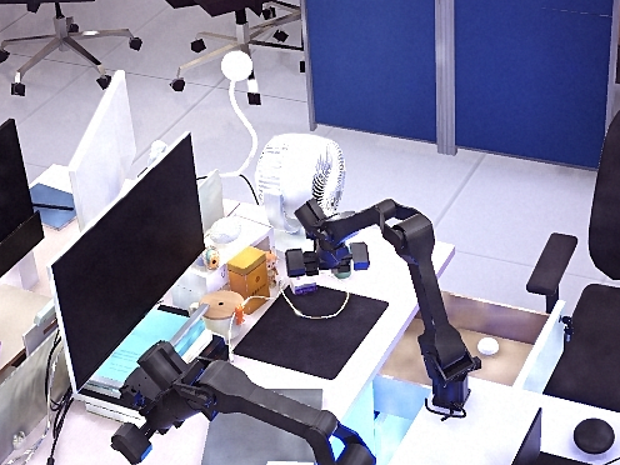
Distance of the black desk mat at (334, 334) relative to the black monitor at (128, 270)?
About 1.7 feet.
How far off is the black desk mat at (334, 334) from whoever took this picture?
About 9.8 feet.
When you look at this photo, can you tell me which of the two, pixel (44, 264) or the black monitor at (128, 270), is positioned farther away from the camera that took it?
Pixel (44, 264).
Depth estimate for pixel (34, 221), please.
About 9.7 feet.
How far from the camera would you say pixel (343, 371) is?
About 9.5 feet.
